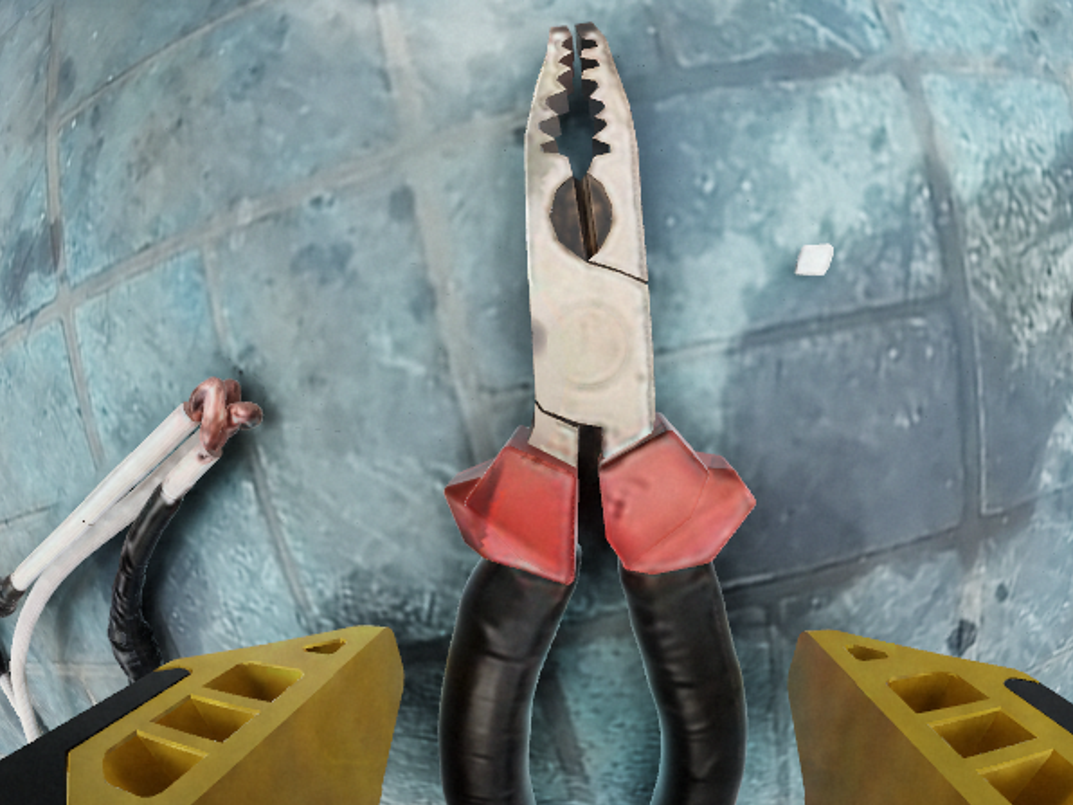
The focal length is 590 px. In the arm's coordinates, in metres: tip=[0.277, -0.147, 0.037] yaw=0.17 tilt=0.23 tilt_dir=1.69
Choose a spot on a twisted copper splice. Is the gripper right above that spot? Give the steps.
Twisted copper splice: pixel (224, 415)
Spot straight below the gripper: (592, 621)
Error right in the image ≈ -0.064 m
Error up in the image ≈ 0.040 m
Image right, in the arm's axes = (cos(yaw), sin(yaw)) = (cos(0.17), sin(0.17)) = (0.986, 0.169)
Image up, in the arm's axes = (-sin(yaw), cos(yaw)) = (-0.169, 0.986)
Move = error right · image right + error up · image up = -0.064 · (0.986, 0.169) + 0.040 · (-0.169, 0.986) = (-0.070, 0.029) m
Target = tip + move = (0.277, -0.147) + (-0.070, 0.029) = (0.207, -0.118) m
Length of the move = √((-0.070)² + 0.029²) = 0.076 m
Lined up (within 0.02 m)? 0.076 ≥ 0.02, so no
